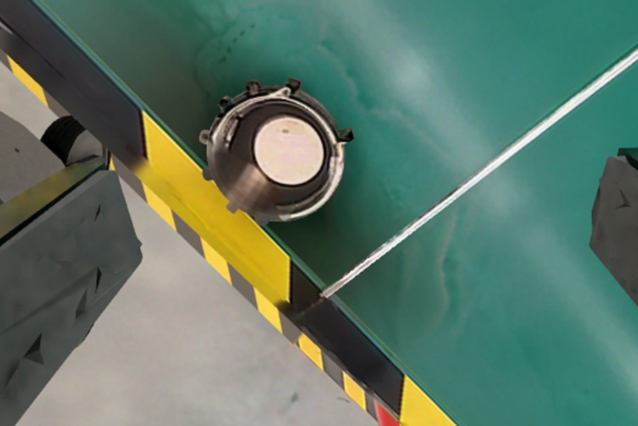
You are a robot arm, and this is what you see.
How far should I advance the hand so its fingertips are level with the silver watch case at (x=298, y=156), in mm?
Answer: 100 mm.
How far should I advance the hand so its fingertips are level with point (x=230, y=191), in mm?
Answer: 93 mm.
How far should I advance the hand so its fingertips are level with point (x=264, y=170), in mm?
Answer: 99 mm.
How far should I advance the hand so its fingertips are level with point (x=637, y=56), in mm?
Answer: 105 mm.
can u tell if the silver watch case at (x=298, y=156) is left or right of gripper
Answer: Left.
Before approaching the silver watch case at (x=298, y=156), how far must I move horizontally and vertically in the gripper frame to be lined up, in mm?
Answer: 25 mm to the left / 28 mm down.
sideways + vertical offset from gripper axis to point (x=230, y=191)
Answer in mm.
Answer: 49 mm to the left / 39 mm down.
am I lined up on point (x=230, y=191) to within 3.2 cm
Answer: No.
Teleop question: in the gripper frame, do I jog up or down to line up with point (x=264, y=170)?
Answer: Down.
